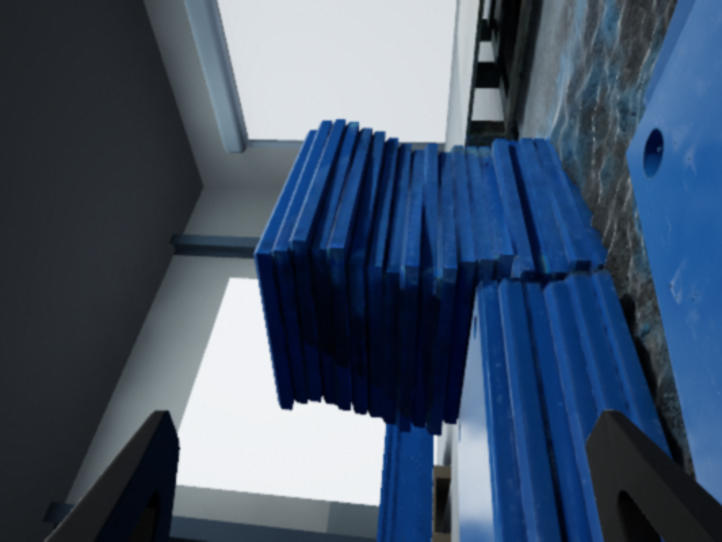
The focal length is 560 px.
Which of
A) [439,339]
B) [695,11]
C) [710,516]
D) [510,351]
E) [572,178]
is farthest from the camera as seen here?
[572,178]

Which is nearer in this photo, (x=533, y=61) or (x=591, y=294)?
(x=591, y=294)

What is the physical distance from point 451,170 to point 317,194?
361mm

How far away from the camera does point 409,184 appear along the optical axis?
1.168 metres

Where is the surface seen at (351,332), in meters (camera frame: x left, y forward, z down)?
(0.017, 1.014, 0.111)

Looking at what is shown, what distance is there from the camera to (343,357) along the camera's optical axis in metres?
1.041

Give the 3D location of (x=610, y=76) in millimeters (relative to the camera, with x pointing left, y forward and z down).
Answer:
(-411, 948, -321)

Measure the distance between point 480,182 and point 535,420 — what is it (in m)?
0.615

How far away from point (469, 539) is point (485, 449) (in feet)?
0.696

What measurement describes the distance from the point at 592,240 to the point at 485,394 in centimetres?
38.0

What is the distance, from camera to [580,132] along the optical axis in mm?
1068

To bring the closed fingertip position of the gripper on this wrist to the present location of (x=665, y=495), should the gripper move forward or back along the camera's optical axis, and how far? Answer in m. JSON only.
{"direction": "back", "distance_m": 0.024}

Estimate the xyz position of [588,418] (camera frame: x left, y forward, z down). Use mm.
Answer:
(-262, 661, 170)

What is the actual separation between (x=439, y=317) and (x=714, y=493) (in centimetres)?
62.2

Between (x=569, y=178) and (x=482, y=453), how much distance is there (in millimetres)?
634

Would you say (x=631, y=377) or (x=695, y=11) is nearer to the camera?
(x=695, y=11)

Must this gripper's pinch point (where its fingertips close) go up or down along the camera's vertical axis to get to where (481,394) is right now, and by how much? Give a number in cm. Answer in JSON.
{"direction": "down", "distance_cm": 13.2}

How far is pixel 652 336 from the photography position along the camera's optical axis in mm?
724

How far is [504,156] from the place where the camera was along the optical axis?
120.8cm

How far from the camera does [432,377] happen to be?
1.037 meters

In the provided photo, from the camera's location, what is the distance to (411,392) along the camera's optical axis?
1.060 metres

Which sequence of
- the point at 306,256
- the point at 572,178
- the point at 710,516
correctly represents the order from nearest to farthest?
1. the point at 710,516
2. the point at 306,256
3. the point at 572,178

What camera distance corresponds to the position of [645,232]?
46.4 cm

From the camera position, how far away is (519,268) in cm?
89.9

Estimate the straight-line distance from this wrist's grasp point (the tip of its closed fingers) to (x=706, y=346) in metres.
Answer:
0.319

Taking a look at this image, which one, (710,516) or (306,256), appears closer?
(710,516)

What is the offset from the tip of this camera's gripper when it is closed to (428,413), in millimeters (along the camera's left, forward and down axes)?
(-125, 972, 243)
